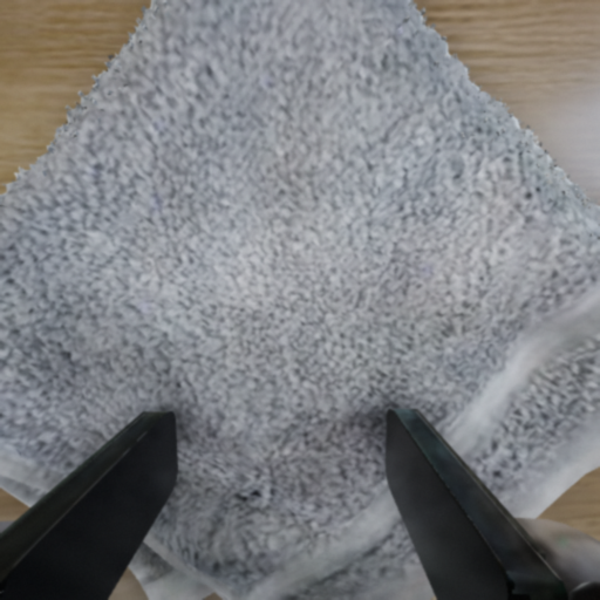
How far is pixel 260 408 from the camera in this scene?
7.1cm

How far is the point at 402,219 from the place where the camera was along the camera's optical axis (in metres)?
0.07

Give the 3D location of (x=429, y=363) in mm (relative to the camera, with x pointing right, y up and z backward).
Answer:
(39, -19, -73)

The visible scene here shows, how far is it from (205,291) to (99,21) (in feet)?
0.32

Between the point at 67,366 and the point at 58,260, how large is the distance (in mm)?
30

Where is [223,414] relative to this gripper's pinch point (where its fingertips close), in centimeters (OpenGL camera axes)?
(-1.7, 0.6, -0.1)

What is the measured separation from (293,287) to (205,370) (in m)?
0.04

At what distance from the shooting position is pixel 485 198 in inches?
2.55

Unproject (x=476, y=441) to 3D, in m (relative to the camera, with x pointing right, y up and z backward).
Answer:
(0.051, -0.041, -0.070)

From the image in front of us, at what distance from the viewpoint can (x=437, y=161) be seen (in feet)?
0.21

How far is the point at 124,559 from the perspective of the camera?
0.05 m

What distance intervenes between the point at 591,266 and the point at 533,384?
3.6cm

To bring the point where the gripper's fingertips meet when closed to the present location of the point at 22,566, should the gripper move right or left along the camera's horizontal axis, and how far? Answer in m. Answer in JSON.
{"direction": "left", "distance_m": 0.028}

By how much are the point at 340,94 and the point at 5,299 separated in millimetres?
98

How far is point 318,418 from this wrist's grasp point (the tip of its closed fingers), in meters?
0.01

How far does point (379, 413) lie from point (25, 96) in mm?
153

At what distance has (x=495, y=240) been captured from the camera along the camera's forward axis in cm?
6.7

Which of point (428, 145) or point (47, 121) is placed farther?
point (47, 121)

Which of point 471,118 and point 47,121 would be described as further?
point 47,121

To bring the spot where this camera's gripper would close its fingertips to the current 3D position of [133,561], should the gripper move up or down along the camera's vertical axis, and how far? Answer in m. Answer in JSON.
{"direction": "down", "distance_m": 0.060}

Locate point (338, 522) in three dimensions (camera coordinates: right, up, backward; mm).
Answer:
(12, -67, -74)

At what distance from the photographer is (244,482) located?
2.96 inches

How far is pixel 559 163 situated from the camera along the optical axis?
3.34 inches

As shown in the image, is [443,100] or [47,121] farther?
[47,121]

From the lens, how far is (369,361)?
7.1cm
